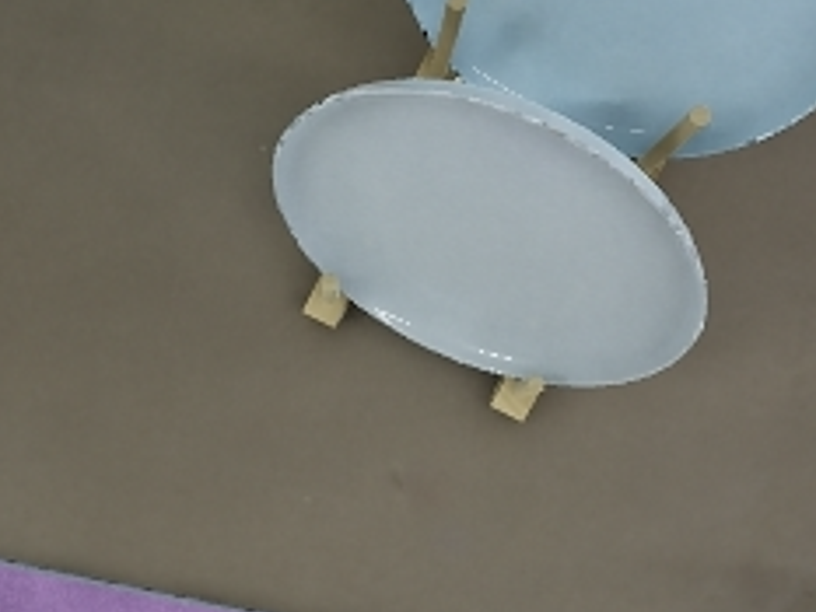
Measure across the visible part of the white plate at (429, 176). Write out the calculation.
Real span ≈ 18.3 cm
Opposite edges: (287, 128), (700, 334)
Span in the image = √((700 − 287)² + (334 − 128)²) = 462 px
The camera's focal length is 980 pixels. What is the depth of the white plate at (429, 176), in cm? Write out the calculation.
Distance = focal length × real span ÷ span in the image = 980 × 18.3 ÷ 462 = 38.8 cm
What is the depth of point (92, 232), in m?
0.512
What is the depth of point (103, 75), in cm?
51.5
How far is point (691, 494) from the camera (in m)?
0.496
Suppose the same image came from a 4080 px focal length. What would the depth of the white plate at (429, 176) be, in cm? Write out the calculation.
Distance = focal length × real span ÷ span in the image = 4080 × 18.3 ÷ 462 = 161.6 cm
